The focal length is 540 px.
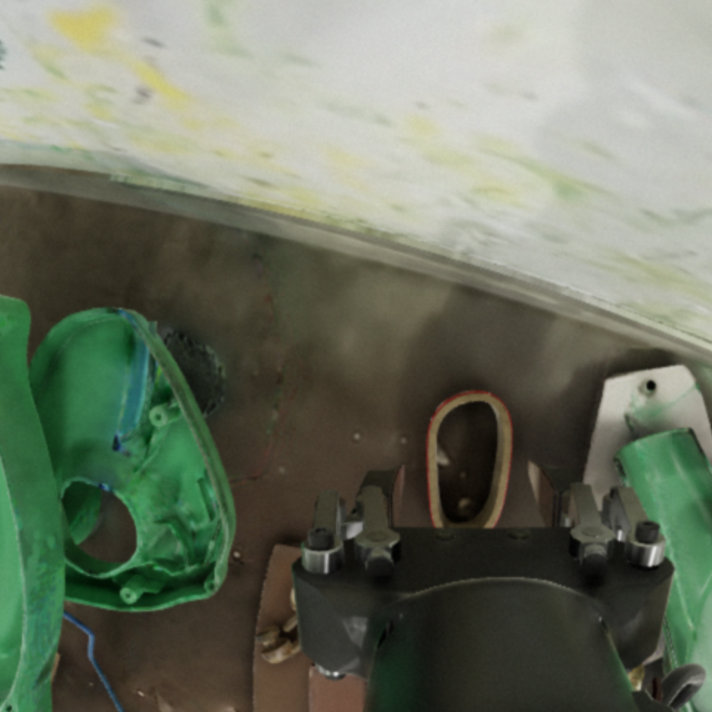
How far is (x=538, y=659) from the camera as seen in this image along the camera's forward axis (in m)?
0.06

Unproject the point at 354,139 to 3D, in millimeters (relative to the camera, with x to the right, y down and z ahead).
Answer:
(-1, -52, 123)

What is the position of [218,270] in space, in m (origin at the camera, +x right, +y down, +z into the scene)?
(-0.074, -0.046, 0.278)

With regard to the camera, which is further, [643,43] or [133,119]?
[133,119]

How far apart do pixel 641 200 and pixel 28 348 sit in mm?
335

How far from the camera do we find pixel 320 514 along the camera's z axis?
13.8 centimetres

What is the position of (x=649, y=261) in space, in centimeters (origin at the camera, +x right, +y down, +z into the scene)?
(8.3, -2.8, 13.6)

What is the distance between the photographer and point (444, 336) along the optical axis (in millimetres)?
258

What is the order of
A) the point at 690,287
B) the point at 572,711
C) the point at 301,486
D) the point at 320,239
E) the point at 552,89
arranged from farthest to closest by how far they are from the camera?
1. the point at 301,486
2. the point at 320,239
3. the point at 690,287
4. the point at 552,89
5. the point at 572,711

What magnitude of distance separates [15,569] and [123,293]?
0.17 meters

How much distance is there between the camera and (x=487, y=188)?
0.421 feet

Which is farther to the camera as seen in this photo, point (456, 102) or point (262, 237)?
point (262, 237)

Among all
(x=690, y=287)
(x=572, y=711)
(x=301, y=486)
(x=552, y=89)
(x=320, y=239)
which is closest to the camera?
(x=572, y=711)

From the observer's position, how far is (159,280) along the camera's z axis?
284mm

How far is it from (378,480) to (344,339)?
0.310 ft

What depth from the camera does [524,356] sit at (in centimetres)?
25.1

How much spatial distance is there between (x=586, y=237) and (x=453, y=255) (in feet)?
0.23

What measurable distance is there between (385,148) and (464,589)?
9.9 cm

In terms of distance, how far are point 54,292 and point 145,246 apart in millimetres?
72

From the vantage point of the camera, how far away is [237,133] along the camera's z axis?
0.456 ft

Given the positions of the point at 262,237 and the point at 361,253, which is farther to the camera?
the point at 262,237

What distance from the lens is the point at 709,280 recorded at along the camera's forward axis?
0.13 meters

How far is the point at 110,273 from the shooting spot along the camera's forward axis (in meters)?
0.29
